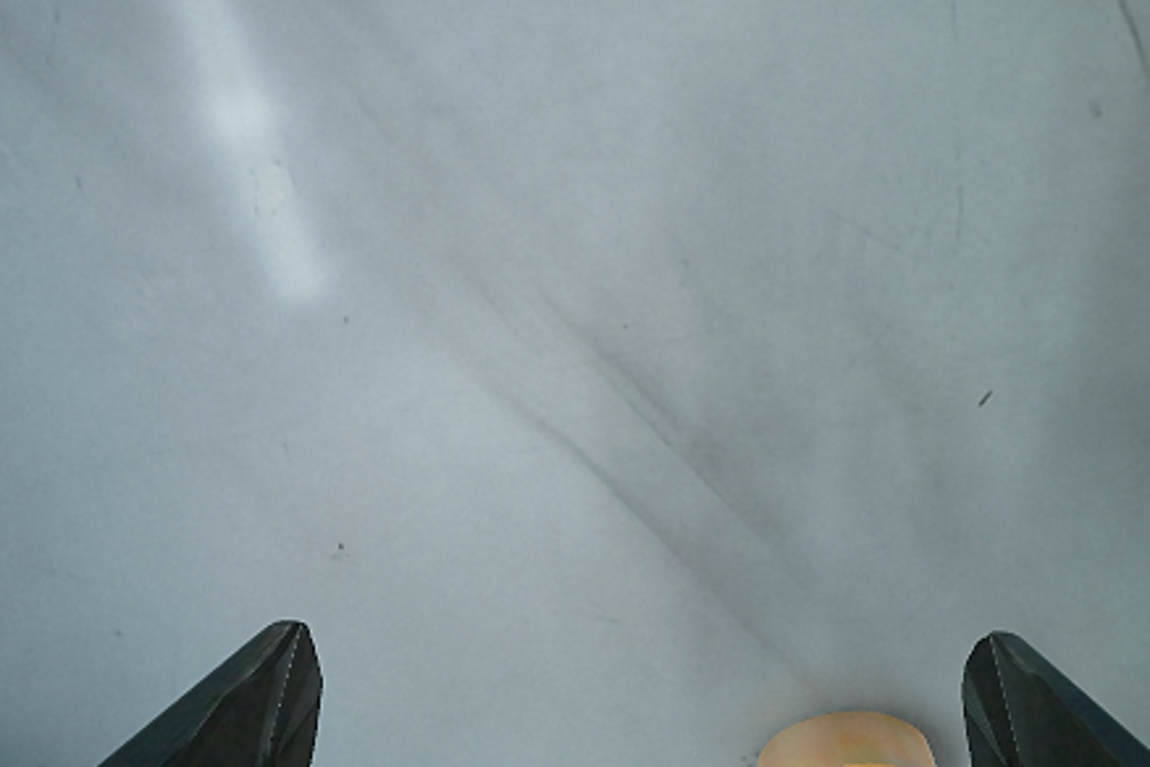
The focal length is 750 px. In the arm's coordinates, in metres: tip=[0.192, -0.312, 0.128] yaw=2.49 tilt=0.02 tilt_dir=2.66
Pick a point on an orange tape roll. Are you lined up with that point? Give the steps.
Orange tape roll: at (862, 765)
Where the gripper would land: (632, 381)
Gap right in the image ≈ 0.061 m
Gap up in the image ≈ -0.112 m
Image right, in the arm's axes = (cos(yaw), sin(yaw)) = (cos(2.49), sin(2.49)) = (-0.795, 0.606)
Image up, in the arm's axes = (-sin(yaw), cos(yaw)) = (-0.606, -0.795)
Move = gap right · image right + gap up · image up = 0.061 · (-0.795, 0.606) + (-0.112) · (-0.606, -0.795) = (0.019, 0.126) m
Goal = tip + move = (0.192, -0.312) + (0.019, 0.126) = (0.211, -0.186) m
Distance to move = √(0.019² + 0.126²) = 0.127 m
Lined up (within 0.02 m)? 0.127 ≥ 0.02, so no
